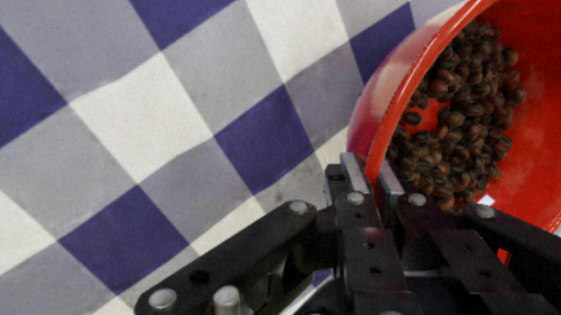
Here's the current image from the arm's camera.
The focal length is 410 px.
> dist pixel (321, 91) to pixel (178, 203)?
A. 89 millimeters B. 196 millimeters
A.
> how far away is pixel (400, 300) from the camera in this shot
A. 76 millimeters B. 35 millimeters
A.
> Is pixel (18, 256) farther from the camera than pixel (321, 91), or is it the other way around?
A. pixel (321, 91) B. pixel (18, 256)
A.
